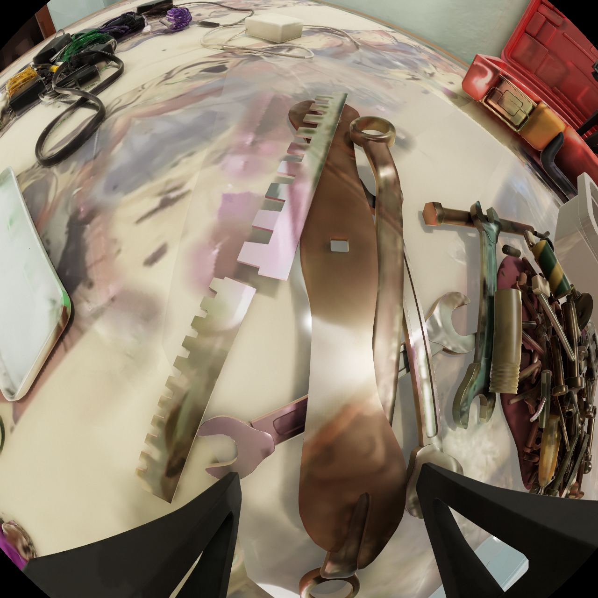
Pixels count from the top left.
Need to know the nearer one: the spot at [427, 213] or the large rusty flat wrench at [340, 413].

The large rusty flat wrench at [340, 413]

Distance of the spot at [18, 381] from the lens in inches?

About 3.5 inches

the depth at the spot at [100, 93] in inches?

About 6.7 inches

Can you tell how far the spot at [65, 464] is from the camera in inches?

About 3.3 inches

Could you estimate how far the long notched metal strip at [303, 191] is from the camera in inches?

About 4.9 inches

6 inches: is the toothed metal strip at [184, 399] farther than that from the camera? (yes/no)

No

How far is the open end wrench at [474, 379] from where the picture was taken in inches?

About 4.4 inches

